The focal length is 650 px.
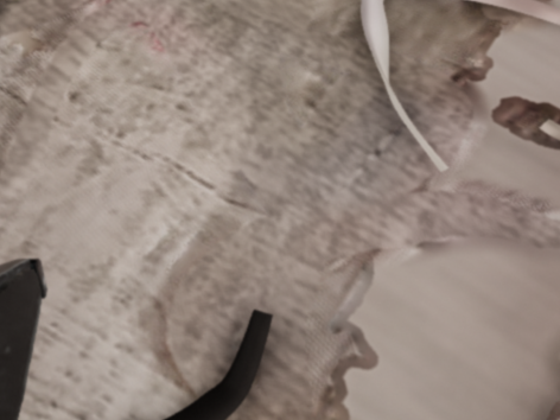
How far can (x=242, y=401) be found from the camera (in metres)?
0.254

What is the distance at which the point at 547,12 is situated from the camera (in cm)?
33.2

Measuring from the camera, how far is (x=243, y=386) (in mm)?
253

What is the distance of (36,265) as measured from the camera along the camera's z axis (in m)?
0.100

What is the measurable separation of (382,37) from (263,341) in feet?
0.531

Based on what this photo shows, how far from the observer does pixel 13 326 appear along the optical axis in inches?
3.54

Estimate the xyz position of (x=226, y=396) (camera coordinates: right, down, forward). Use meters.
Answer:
(-0.021, 0.073, 0.252)

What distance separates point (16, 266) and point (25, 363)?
0.014 meters

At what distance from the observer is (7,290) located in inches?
3.47

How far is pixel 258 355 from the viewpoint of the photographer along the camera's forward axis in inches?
10.03

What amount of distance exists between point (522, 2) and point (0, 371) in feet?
1.054

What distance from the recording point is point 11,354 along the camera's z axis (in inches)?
3.49

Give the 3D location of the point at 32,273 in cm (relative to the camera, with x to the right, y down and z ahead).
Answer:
(-3.8, 1.0, 9.9)

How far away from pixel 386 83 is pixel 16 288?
0.238 metres

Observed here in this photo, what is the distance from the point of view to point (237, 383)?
25.4 centimetres

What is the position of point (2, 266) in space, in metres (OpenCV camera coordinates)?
(-0.041, 0.008, 0.095)

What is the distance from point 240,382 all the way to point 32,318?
165 millimetres
